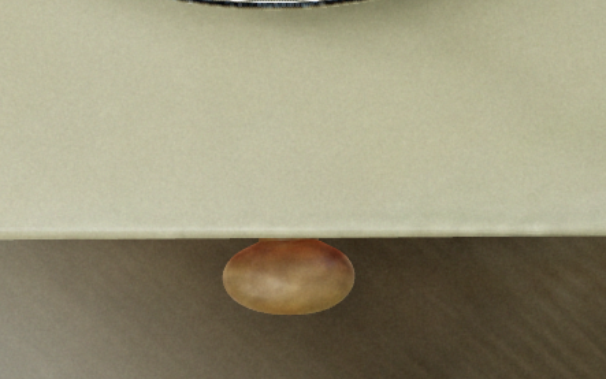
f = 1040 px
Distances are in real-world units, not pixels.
how far the spot at pixel (543, 108) from the spot at pixel (510, 29)
1.1 centimetres
Which is at less depth: the spot at pixel (307, 103) or the spot at pixel (512, 279)?
the spot at pixel (307, 103)
Given the spot at pixel (356, 309) and the spot at pixel (510, 29), return the one closer to the camera.
the spot at pixel (510, 29)
Where along the depth axis is the spot at pixel (527, 334), counting from the camera?
24.1 centimetres
